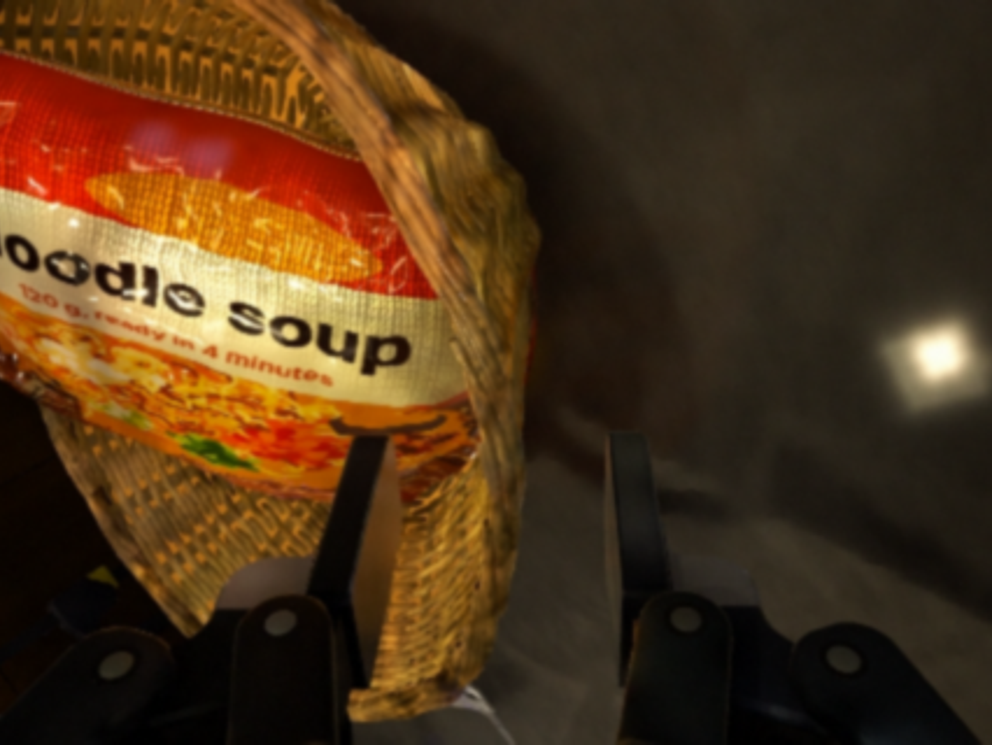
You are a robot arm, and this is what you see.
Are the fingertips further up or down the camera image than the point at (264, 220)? Down.
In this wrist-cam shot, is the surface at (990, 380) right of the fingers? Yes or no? Yes.
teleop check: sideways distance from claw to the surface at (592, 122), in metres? right 0.018
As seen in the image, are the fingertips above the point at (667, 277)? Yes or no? No.
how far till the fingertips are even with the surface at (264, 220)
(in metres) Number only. 0.056
